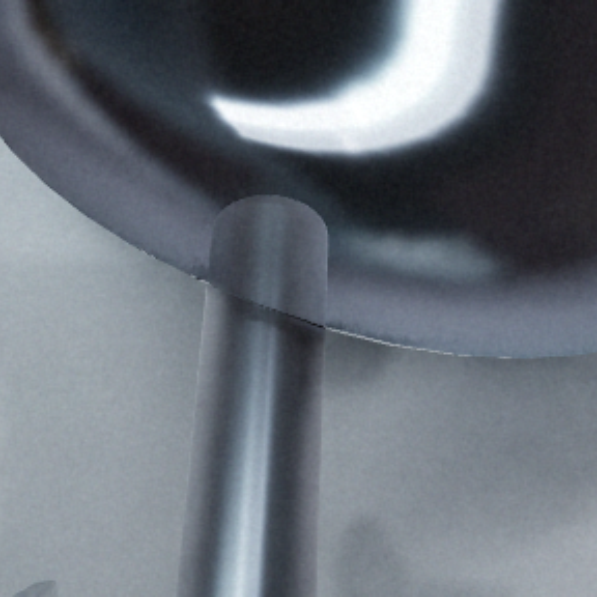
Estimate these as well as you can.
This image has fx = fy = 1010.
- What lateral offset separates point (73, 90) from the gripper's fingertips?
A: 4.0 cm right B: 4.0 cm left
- B
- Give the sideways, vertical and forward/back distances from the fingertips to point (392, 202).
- 1.5 cm right, 1.7 cm up and 9.1 cm forward
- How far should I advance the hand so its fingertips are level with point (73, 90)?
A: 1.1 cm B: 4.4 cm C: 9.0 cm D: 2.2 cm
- C
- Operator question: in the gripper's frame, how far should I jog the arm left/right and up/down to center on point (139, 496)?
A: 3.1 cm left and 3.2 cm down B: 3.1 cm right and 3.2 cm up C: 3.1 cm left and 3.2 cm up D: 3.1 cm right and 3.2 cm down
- A
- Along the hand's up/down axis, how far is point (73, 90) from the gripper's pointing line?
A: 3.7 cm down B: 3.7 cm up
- B
